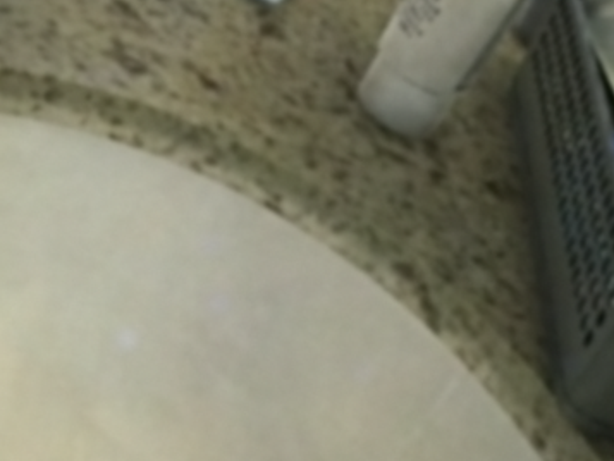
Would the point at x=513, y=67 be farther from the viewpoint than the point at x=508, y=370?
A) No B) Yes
B) Yes
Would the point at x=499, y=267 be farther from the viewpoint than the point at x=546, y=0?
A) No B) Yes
A) No
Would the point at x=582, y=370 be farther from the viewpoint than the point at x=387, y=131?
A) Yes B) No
B) No
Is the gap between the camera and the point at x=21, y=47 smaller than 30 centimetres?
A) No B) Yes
A) No
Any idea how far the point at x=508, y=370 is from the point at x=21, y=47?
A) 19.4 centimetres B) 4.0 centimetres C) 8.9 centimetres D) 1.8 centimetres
A) 19.4 centimetres
